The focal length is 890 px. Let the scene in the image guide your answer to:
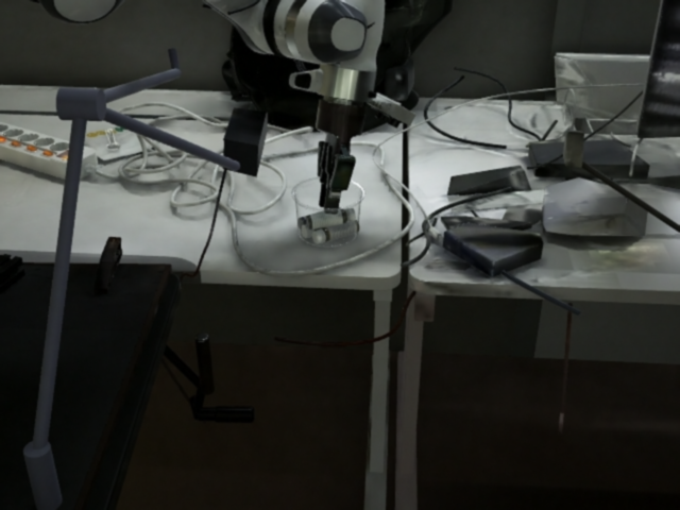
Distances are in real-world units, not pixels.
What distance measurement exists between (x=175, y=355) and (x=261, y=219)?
33.1 centimetres

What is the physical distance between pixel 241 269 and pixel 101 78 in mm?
881

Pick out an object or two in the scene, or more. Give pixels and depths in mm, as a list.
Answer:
- power brick [510, 254]: 1359 mm
- container [328, 225]: 1407 mm
- white power cable [231, 210]: 1510 mm
- pale grey angular block [577, 214]: 1485 mm

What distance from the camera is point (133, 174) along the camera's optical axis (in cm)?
164.1

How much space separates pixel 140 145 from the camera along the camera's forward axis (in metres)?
1.75

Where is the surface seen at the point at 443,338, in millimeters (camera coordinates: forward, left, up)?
(2348, -274, -220)

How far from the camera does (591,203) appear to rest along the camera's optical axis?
59.50 inches

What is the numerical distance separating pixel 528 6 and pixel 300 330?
100.9cm

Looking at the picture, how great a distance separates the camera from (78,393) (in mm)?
1065

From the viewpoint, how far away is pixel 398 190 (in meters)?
1.61

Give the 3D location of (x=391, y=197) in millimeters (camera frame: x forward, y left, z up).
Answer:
(1586, -92, 103)

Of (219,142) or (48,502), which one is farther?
(219,142)

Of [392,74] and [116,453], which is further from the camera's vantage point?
[392,74]

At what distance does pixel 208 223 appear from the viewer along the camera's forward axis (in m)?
1.50

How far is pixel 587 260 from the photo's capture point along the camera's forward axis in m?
1.40

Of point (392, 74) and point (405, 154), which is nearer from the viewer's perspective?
point (392, 74)

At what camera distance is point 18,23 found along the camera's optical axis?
198.2cm

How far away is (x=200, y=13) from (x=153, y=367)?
105.6 centimetres
